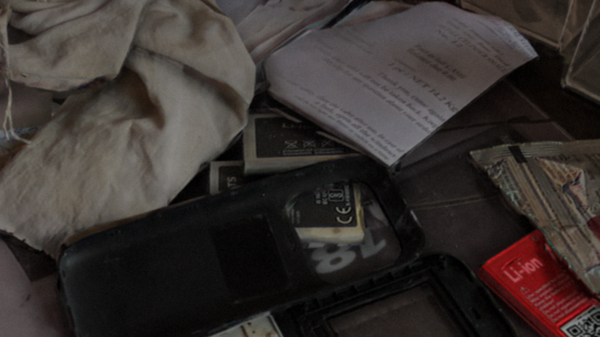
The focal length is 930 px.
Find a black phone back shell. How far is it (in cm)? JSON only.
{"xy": [136, 290], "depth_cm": 29.4}
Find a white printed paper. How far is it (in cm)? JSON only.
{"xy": [384, 86], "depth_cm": 33.7}
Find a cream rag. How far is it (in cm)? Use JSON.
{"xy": [129, 95], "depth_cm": 32.1}
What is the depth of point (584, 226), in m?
0.305
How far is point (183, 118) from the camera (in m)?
0.317
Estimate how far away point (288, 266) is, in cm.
30.0
